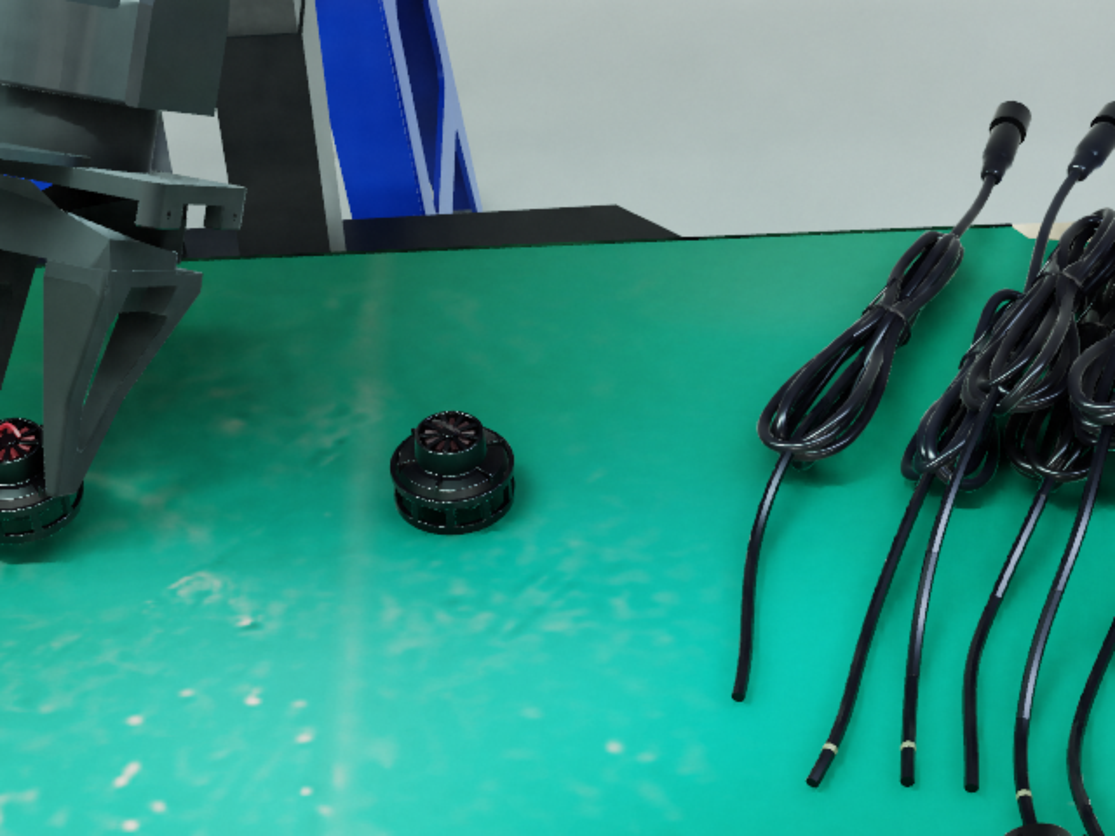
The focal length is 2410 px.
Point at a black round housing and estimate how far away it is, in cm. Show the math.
Position in the image: (436, 453)
Endpoints: (390, 472), (513, 472)
Size in the image = 513 - 390 = 123 px
Actual size ≈ 3.9 cm
Distance = focal length · actual size / size in the image = 2410 · 3.9 / 123 = 76.4 cm
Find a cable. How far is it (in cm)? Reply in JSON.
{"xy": [884, 343], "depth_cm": 78.8}
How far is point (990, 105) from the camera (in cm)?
228.2
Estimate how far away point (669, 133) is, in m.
2.269
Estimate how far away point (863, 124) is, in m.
2.266
